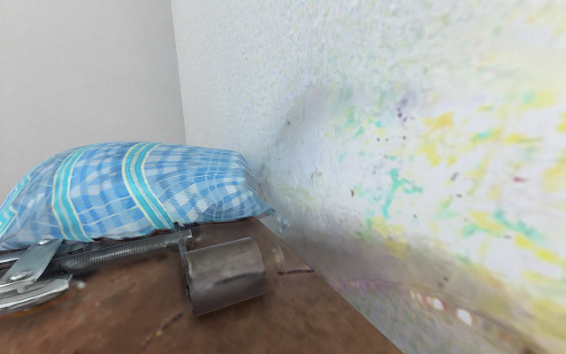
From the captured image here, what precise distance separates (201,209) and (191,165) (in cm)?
5.9

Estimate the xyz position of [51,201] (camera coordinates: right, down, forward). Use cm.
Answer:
(-21.8, 2.3, 25.1)

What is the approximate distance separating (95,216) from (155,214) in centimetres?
5.4

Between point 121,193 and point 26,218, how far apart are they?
9.2 centimetres

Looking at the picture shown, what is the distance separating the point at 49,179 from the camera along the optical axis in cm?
25.2

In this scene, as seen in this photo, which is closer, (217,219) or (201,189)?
(201,189)

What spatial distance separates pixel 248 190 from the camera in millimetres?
335

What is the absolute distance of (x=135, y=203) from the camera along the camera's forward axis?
0.270 metres

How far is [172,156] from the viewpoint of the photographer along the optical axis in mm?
328

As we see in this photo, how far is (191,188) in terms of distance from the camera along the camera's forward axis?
0.931 ft

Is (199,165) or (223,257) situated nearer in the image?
(223,257)

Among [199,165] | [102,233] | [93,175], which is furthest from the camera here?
[199,165]

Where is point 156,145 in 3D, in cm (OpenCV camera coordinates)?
(-16.6, -4.1, 35.1)

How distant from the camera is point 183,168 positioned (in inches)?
11.90

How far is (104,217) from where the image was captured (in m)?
0.266

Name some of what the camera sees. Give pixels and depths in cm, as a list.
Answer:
- grey metal bushing (237, 273): 18.4 cm
- grey bearing puller (43, 258): 21.8 cm

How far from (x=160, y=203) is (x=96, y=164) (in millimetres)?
70

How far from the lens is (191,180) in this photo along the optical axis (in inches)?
11.35
